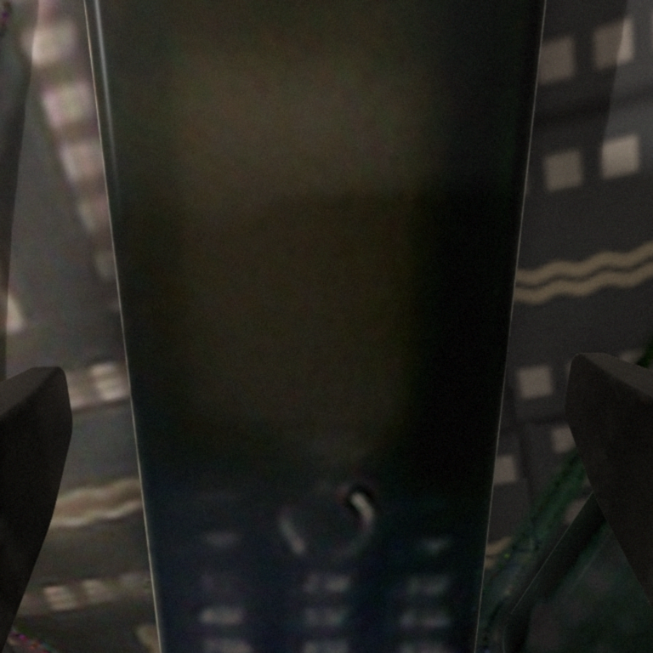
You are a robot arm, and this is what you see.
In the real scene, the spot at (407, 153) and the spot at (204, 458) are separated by 5.5cm, point to point.
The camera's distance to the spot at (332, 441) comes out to 11.6cm.
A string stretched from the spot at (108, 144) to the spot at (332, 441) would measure 5.4cm.
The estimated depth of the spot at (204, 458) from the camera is 11.6cm.
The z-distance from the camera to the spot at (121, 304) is 10.7cm.
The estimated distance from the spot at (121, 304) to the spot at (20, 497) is 3.0cm.
